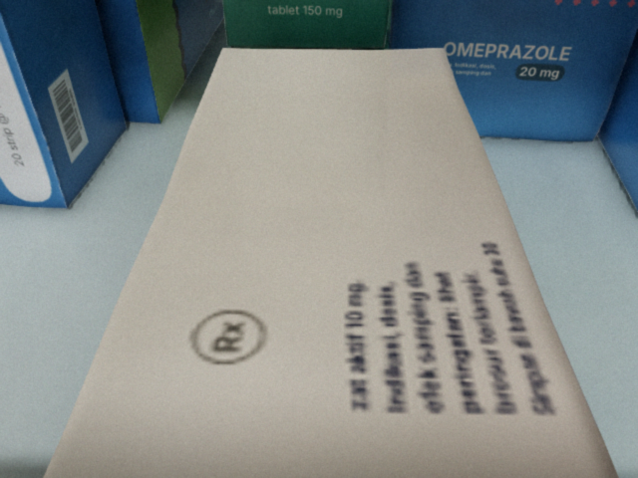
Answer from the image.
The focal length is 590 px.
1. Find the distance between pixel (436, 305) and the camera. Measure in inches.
around 4.1in
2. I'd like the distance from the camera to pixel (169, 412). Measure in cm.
around 8.5cm
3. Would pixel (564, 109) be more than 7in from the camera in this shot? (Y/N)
Y
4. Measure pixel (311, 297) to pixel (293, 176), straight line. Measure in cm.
around 4.1cm
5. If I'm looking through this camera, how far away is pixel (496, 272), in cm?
around 11.0cm
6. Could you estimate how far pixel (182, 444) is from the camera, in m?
around 0.081m
